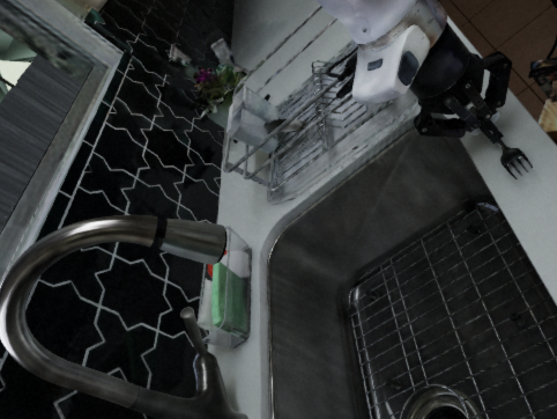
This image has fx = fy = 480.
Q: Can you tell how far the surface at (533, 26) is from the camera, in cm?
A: 197.5 centimeters
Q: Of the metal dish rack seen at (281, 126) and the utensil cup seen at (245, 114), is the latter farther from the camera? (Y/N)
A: Y
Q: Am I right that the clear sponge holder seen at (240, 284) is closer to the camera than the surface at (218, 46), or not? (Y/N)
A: Y
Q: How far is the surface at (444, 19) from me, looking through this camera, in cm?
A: 47.1 centimeters
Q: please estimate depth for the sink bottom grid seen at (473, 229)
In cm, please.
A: 83.1 centimeters
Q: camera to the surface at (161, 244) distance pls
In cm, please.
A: 51.7 centimeters
